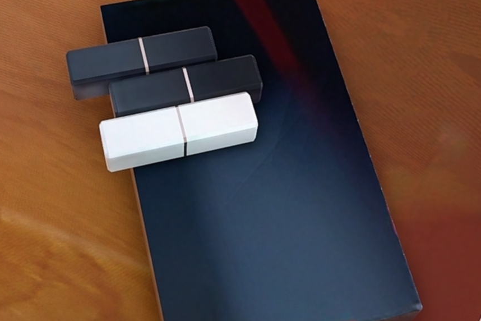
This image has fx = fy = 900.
At full length, the white square lipstick at [169, 131] measures close to 3 inches.
The width across the white square lipstick at [169, 131] works out to 1 inch.
